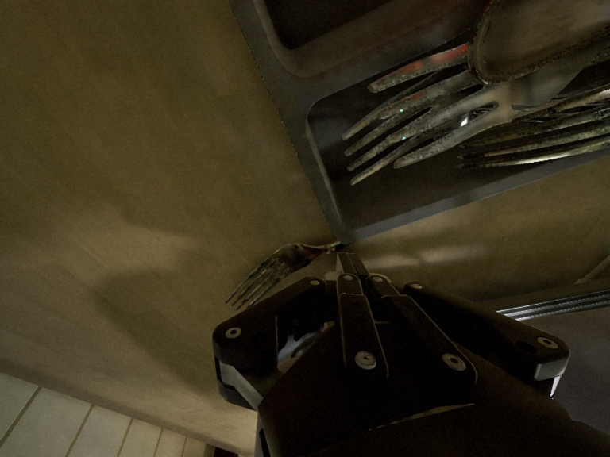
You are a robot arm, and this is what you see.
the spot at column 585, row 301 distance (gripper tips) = 22 centimeters
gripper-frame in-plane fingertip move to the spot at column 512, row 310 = 14 centimeters to the right, 4 centimeters down
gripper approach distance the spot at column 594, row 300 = 2 centimeters
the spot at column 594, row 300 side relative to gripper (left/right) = right
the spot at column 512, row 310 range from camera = 19 centimeters
